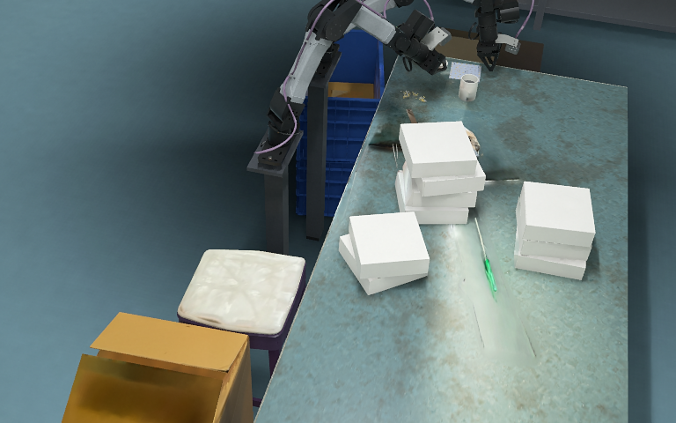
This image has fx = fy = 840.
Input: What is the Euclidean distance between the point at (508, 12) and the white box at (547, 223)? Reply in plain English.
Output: From the point at (508, 12) to the white box at (547, 223) it is 0.87 meters.
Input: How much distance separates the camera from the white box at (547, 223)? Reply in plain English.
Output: Along the camera's viewing axis, the white box at (547, 223) is 2.02 meters out.
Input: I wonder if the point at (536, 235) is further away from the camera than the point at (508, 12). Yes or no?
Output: no
